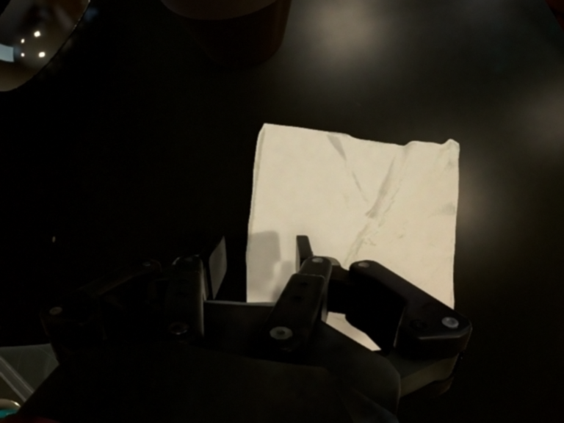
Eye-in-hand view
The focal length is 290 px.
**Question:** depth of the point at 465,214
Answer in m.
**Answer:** 0.191 metres

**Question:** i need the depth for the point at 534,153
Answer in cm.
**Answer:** 18.9 centimetres

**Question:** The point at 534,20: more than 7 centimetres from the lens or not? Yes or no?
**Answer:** yes

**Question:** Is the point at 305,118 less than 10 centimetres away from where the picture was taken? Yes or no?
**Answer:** no

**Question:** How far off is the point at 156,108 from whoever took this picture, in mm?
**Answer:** 185 millimetres

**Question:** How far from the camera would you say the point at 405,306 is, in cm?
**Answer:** 8.3 centimetres

